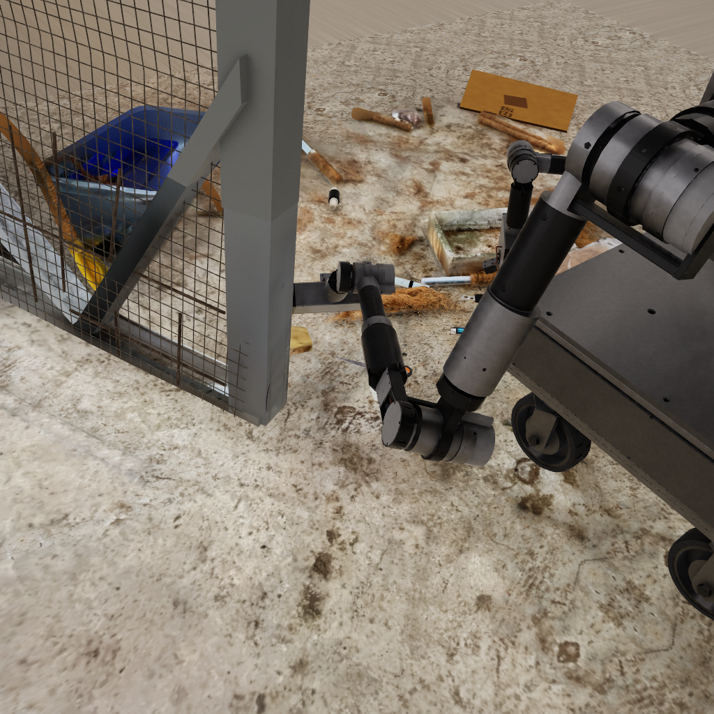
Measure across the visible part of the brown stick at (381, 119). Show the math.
True size ≈ 21.2 cm
Opposite edges: (352, 112), (412, 128)
Apparent size = sqrt((412 - 352)^2 + (128 - 112)^2) = 62 px
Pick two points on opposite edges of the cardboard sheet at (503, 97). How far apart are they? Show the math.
True size ≈ 39.9 cm
Opposite edges: (465, 88), (572, 115)
Apparent size = sqrt((572 - 465)^2 + (115 - 88)^2) = 110 px
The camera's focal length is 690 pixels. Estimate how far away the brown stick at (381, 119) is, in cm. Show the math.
Distance from the camera = focal length * true size / apparent size = 690 * 21.2 / 62 = 235.9 cm
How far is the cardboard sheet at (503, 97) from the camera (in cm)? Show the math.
Distance from the camera = focal length * true size / apparent size = 690 * 39.9 / 110 = 250.3 cm
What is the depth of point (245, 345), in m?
1.061
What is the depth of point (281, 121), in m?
0.819
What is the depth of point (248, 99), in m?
0.800
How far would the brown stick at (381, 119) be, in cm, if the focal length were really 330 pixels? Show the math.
Distance from the camera = focal length * true size / apparent size = 330 * 21.2 / 62 = 112.8 cm
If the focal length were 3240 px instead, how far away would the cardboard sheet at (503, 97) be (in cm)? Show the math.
Distance from the camera = focal length * true size / apparent size = 3240 * 39.9 / 110 = 1175.2 cm
